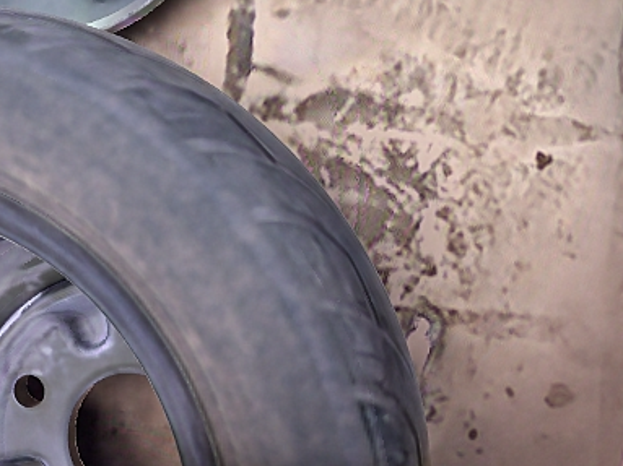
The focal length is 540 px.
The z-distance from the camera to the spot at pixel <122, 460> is 0.287 m.
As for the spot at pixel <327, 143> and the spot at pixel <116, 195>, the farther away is the spot at pixel <327, 143>.
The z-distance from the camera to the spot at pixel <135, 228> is 0.146 m.
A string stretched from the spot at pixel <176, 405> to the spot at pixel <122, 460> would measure 0.158 m.
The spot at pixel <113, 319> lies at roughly 0.159 m from the camera.
